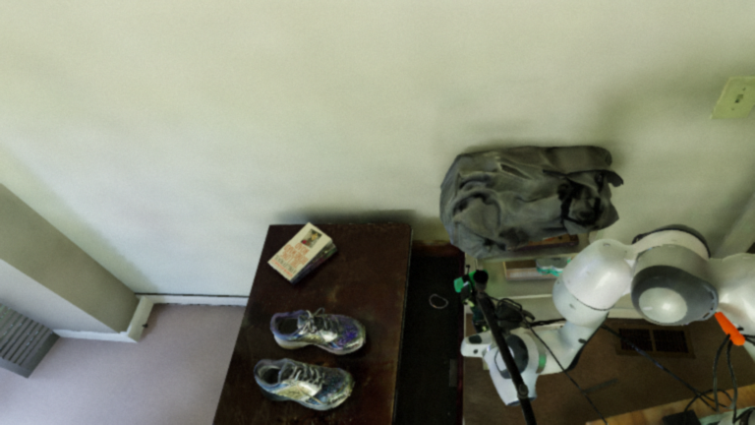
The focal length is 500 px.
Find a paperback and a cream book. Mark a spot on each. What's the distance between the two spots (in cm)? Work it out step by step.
Paperback: at (331, 247), depth ≈ 156.4 cm
Cream book: at (298, 257), depth ≈ 154.6 cm
Difference across the image ≈ 10.5 cm
Depth difference = 156.4 − 154.6 = 1.8 cm
Total distance = √(difference across the image² + depth difference²) = √(10.5² + 1.8²) = 10.7 cm
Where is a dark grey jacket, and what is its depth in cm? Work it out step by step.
Position in the image: (493, 216)
Edges: (524, 145), (537, 241)
Size in pixels = √((537 − 524)² + (241 − 145)²) = 97 px
Actual size ≈ 25.6 cm
Depth = focal length × actual size ÷ size in pixels = 500 × 25.6 ÷ 97 = 132.0 cm
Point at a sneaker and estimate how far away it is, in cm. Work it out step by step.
Position in the image: (313, 330)
Edges: (270, 324), (365, 334)
Size in pixels = √((365 − 270)² + (334 − 324)²) = 96 px
Actual size ≈ 25.8 cm
Depth = focal length × actual size ÷ size in pixels = 500 × 25.8 ÷ 96 = 134.4 cm
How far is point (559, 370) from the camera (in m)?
1.146
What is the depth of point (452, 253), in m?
1.622
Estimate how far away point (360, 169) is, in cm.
150.6
